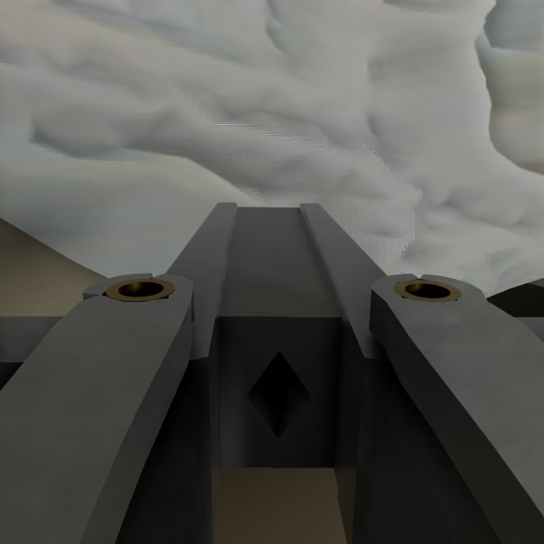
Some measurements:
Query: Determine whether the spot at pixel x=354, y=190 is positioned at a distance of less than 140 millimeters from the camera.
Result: no
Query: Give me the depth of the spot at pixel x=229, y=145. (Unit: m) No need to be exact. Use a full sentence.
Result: Seen from the camera, the spot at pixel x=229, y=145 lies at a depth of 0.18 meters.
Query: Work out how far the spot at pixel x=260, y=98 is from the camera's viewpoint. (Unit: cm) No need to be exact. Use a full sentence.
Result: From where the picture was taken, the spot at pixel x=260, y=98 is about 18 centimeters away.
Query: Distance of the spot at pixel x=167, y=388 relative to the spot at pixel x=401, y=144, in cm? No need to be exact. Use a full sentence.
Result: The 3D distance between the spot at pixel x=401, y=144 and the spot at pixel x=167, y=388 comes to 17 centimeters.
